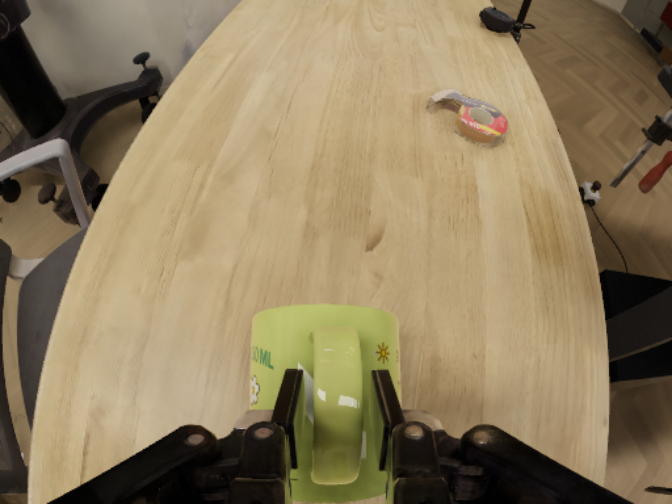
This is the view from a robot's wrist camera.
depth to the spot at pixel column 205, row 289: 24.5 centimeters
depth to the tape roll at column 492, row 131: 30.4 centimeters
depth to the spot at pixel column 366, row 155: 30.6 centimeters
depth to the tape measure at column 491, row 13: 42.6 centimeters
depth to the spot at pixel column 147, row 19: 97.4 centimeters
depth to the spot at pixel column 147, row 441: 19.0 centimeters
nearest pick (the spot at pixel column 428, row 463, the spot at pixel column 311, row 208): the spot at pixel column 428, row 463
